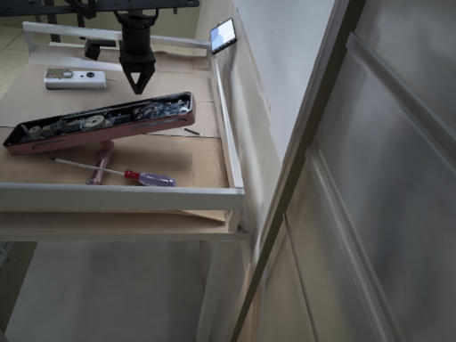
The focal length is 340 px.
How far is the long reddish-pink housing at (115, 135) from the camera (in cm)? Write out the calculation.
Physical size ~ 35.9 cm
Opposite edges: (11, 155), (195, 120)
Apparent size = sqrt((195 - 11)**2 + (155 - 120)**2) = 187 px
Depth = focal length * physical size / apparent size = 340 * 35.9 / 187 = 65.3 cm
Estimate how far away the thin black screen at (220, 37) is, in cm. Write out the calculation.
Physical size ~ 7.7 cm
Opposite edges: (211, 42), (235, 29)
Apparent size = sqrt((235 - 211)**2 + (42 - 29)**2) = 27 px
Depth = focal length * physical size / apparent size = 340 * 7.7 / 27 = 97.0 cm
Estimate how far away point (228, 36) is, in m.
0.93
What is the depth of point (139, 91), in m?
0.78
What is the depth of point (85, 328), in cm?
88.6
